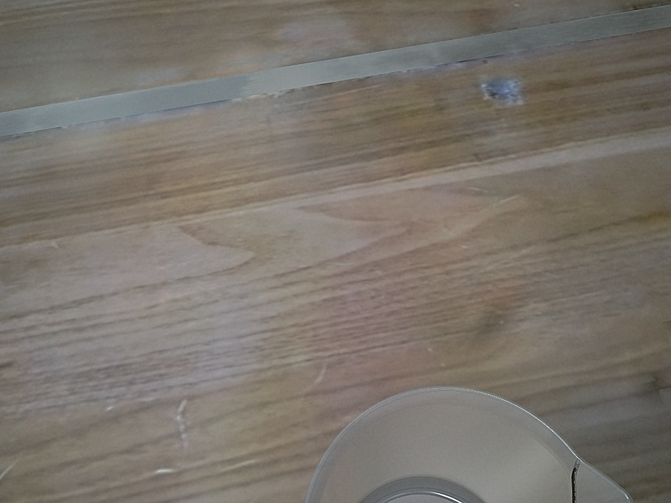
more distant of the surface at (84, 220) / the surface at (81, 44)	the surface at (81, 44)
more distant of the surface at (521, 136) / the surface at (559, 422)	the surface at (521, 136)
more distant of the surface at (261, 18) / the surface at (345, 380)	the surface at (261, 18)
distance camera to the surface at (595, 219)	328 mm
